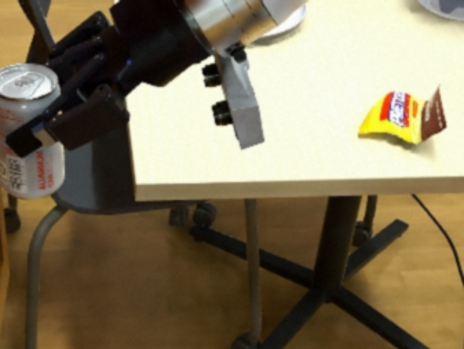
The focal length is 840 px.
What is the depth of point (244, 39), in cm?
62.4
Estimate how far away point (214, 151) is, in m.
1.115
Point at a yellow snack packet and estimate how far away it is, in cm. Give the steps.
Location: (423, 115)
Opposite edges: (360, 124), (443, 112)
Size in pixels = √((443 - 360)² + (124 - 112)²) = 84 px
Physical size ≈ 10.8 cm
Depth = focal length · physical size / size in pixels = 840 · 10.8 / 84 = 108.0 cm
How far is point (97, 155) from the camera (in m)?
1.626
